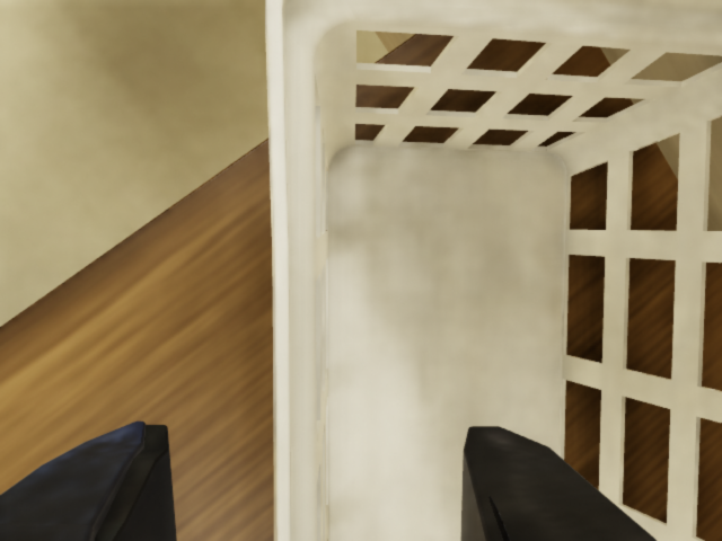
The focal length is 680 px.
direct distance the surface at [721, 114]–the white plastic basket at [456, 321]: 0.07 m
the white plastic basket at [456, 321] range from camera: 0.16 m
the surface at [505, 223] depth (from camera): 0.16 m
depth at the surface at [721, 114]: 0.13 m
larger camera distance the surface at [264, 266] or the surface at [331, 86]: the surface at [264, 266]
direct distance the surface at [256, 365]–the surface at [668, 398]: 0.09 m
